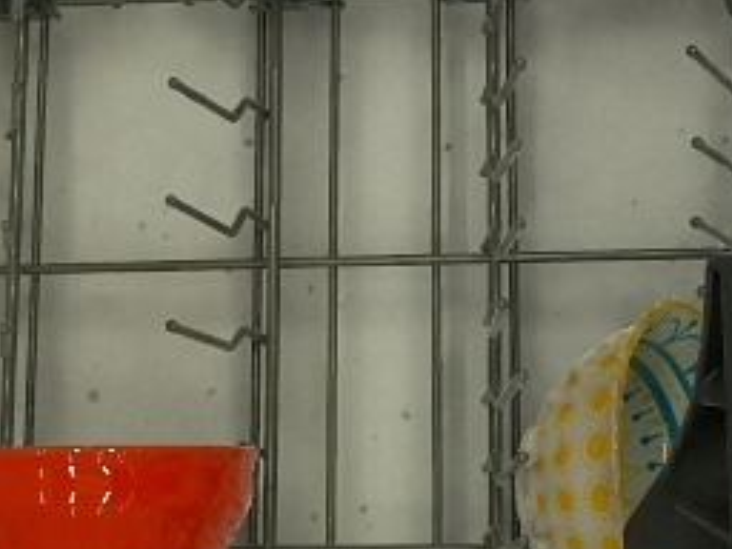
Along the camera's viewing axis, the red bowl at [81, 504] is 71.7 cm out.
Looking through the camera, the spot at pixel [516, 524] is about 79.8 cm away.
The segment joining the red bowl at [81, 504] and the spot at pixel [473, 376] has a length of 19.4 cm.
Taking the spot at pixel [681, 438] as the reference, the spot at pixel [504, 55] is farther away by 26.1 cm.
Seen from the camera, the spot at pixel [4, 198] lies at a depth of 89.1 cm.
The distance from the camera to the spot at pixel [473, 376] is 85.2 cm.
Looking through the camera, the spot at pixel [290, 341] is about 86.3 cm away.
